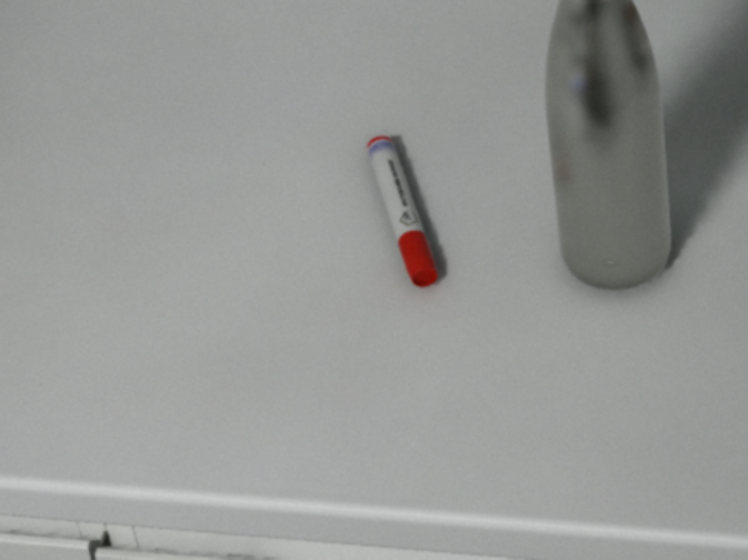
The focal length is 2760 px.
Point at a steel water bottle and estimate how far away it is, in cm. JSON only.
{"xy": [611, 193], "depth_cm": 165.2}
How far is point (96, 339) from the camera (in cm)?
173.8
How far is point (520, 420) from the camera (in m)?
1.644
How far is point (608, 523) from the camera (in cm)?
157.9
